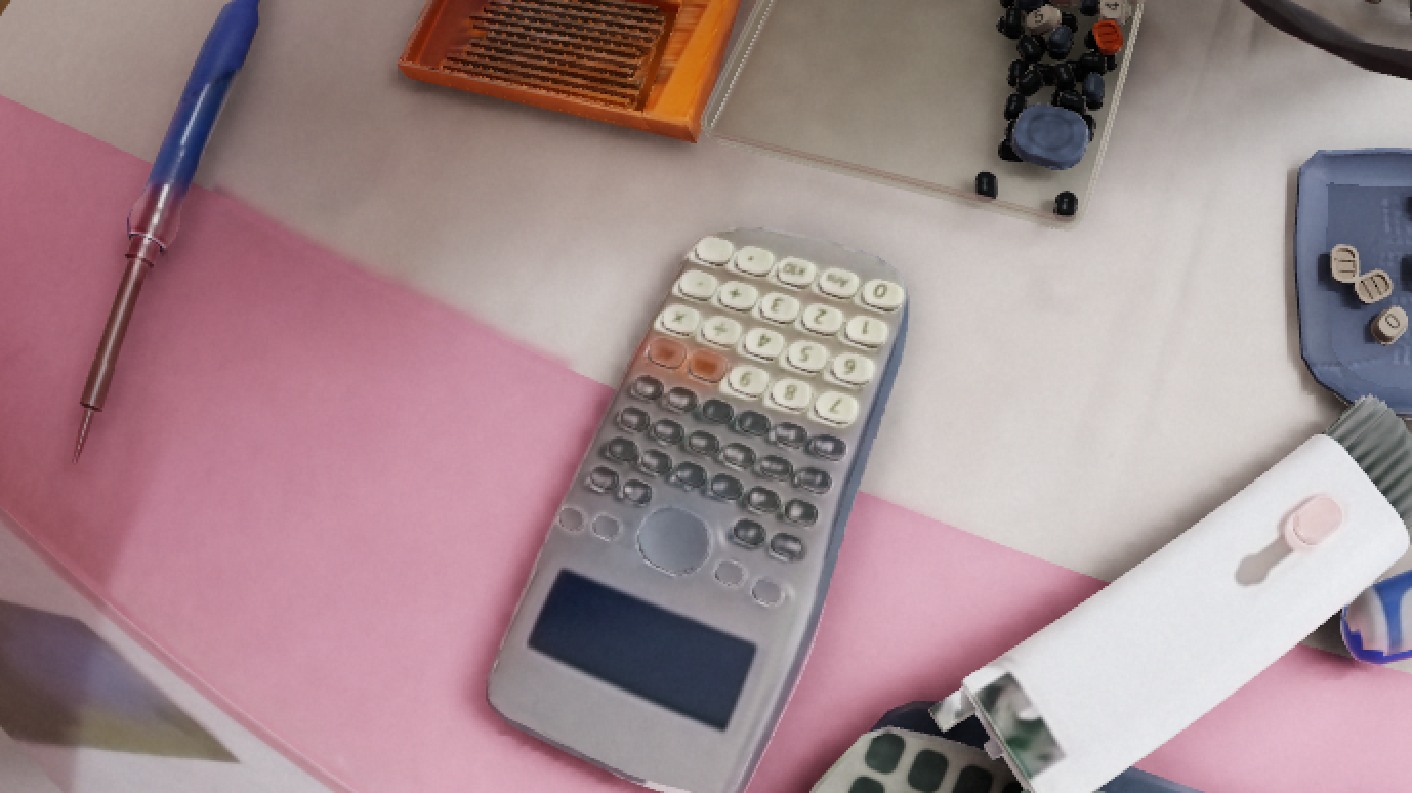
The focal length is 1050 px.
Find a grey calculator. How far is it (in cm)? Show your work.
Location: (699, 558)
Edges: (604, 769), (827, 240)
Size in pixels = sqrt((827 - 604)^2 + (769 - 240)^2) = 574 px
Physical size: about 16.0 cm
Depth = focal length * physical size / size in pixels = 1050 * 16.0 / 574 = 29.3 cm
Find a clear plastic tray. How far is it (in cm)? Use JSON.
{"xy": [915, 42], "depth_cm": 33.4}
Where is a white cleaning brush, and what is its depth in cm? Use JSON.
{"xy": [1171, 615], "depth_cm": 22.3}
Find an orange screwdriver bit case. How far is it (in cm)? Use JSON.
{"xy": [589, 54], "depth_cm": 35.4}
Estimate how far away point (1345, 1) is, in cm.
30.8
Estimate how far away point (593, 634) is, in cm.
26.8
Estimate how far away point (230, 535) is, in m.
0.318
